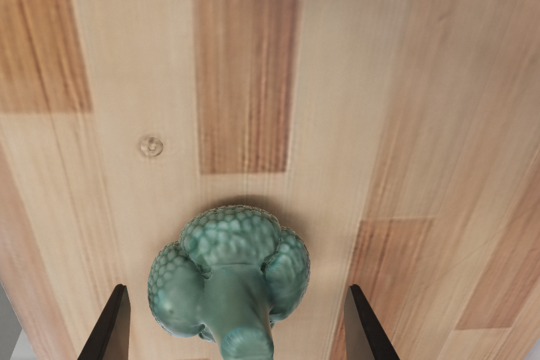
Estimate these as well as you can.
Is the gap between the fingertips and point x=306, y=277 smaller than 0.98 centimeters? no
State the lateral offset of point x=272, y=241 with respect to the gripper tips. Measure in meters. 0.011 meters to the right
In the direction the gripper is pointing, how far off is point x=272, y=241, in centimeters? 1.0 centimeters
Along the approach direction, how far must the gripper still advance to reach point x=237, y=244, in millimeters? 6 millimeters
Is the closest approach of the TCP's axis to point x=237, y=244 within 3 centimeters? yes
